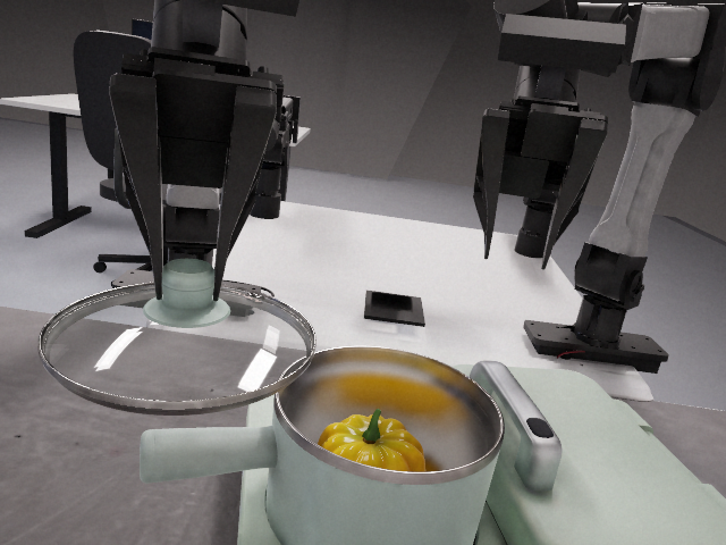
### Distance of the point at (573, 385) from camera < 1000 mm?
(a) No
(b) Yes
b

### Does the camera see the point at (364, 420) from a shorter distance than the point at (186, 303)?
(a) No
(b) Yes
a

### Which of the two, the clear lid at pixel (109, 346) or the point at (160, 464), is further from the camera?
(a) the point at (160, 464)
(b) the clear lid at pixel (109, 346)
a

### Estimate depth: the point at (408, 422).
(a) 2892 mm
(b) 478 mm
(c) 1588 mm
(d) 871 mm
b

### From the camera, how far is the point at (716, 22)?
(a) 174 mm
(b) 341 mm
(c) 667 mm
c

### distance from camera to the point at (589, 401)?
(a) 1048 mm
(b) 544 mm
b

